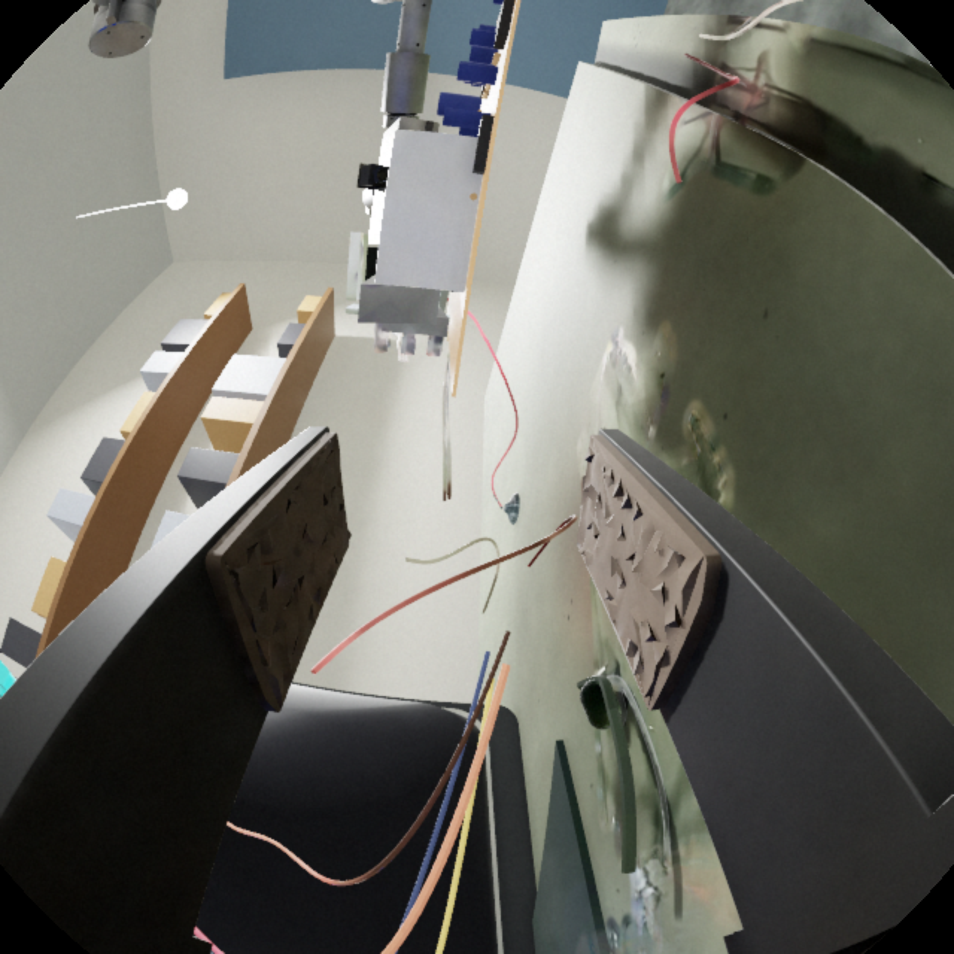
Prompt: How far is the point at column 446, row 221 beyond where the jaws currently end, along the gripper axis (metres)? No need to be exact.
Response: 0.09

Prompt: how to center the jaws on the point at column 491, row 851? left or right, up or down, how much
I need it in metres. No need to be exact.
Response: right: 0.02 / down: 0.44

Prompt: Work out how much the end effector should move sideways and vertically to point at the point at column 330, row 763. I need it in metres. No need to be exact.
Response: left: 0.11 / down: 0.28

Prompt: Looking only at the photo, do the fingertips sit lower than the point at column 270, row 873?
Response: no

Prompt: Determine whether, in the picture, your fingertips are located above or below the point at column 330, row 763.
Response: above

